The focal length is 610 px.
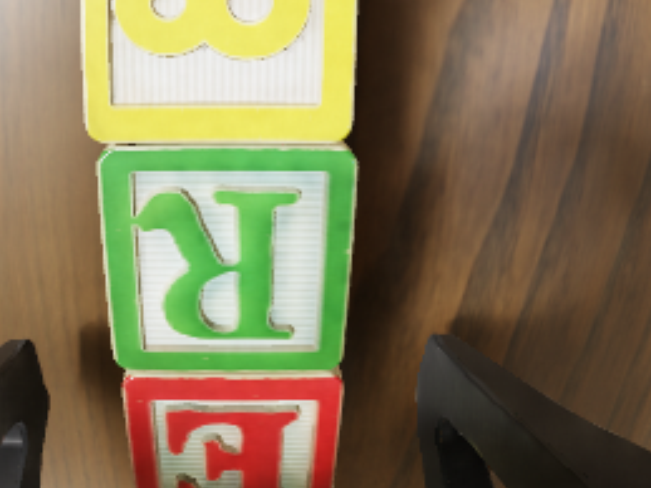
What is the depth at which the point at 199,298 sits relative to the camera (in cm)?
7.3

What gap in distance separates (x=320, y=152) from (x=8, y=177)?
0.190ft

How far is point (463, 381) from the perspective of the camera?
82 mm

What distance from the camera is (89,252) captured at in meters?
0.10

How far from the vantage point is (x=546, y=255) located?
112mm

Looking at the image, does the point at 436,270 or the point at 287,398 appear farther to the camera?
the point at 436,270

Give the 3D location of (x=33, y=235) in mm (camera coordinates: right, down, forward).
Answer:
(-50, -2, 97)

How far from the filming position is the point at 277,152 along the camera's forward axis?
0.222 ft

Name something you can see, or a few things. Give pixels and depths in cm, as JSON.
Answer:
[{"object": "cube", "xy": [164, 18], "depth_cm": 6.0}]

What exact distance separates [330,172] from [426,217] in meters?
0.04

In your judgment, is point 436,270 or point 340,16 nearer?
point 340,16

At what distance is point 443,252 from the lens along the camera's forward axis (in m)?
0.11

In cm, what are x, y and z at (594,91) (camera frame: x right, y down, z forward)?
(4.9, -2.7, 10.1)

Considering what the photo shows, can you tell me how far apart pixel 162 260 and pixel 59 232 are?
0.121 ft

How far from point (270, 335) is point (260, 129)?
0.085 feet

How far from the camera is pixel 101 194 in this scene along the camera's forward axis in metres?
0.07

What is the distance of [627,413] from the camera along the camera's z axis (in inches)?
5.14
